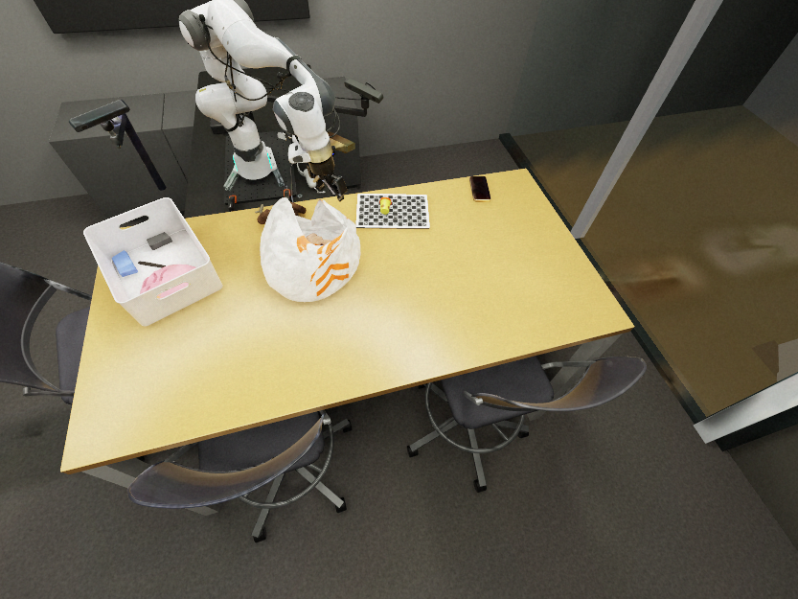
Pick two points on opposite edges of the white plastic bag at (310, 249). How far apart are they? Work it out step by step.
Actual size ≈ 33.5 cm
Edges: (260, 249), (359, 249)
Size in pixels = 359 − 260 = 99 px
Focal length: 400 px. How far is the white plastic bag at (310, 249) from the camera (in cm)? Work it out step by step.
Distance from the camera = focal length × actual size ÷ size in pixels = 400 × 33.5 ÷ 99 = 135.4 cm
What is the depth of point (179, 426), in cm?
116.0
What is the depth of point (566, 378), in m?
1.797
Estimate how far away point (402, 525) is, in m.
1.927
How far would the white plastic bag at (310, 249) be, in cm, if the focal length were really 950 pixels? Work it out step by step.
Distance from the camera = focal length × actual size ÷ size in pixels = 950 × 33.5 ÷ 99 = 321.5 cm
